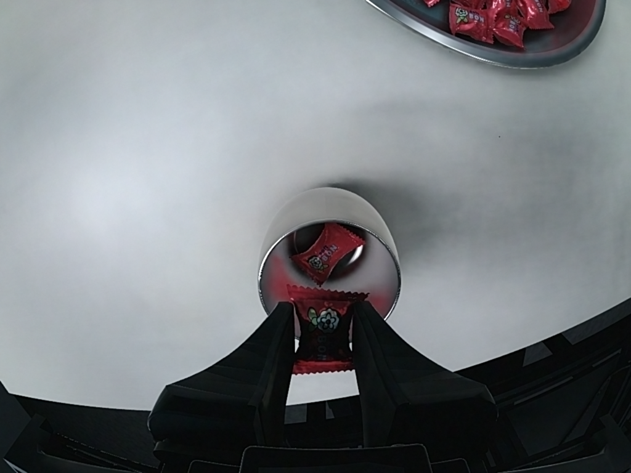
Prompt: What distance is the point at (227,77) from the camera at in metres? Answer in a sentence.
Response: The depth is 0.176m.

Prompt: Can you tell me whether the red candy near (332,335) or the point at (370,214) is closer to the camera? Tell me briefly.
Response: Looks like the red candy near (332,335).

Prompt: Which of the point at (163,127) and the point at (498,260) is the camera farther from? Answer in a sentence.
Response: It would be the point at (498,260).

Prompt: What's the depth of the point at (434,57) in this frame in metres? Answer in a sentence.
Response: I'd say 0.170m.

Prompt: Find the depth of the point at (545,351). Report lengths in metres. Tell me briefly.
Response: Around 1.181m.

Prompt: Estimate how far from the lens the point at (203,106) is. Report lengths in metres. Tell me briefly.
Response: Depth: 0.182m.

